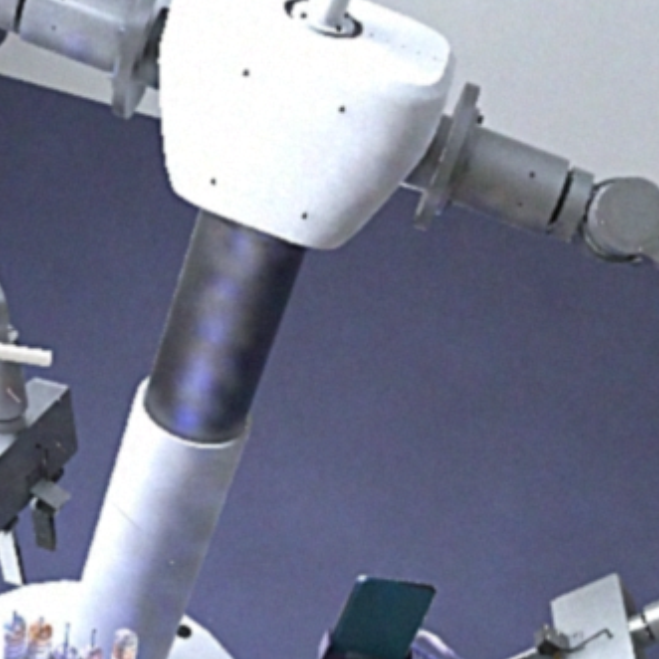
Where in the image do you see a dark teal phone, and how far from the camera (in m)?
(399, 604), 1.480 m

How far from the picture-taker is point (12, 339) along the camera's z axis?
1.527 metres

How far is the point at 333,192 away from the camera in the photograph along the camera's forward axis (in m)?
1.803

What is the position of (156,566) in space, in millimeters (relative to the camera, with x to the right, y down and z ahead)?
(-239, 326, 2172)

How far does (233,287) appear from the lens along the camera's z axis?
75.75 inches

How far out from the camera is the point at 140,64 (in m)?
1.823

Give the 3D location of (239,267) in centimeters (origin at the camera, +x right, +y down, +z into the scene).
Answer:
(-10.7, -7.3, 190.8)

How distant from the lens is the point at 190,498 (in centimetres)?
210.5

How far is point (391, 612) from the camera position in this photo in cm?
148.5

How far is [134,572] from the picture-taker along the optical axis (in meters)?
2.181

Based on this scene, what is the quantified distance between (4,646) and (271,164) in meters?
0.622

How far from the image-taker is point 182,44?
1752 millimetres

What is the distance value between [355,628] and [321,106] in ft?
1.912

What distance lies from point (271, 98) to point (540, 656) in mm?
679
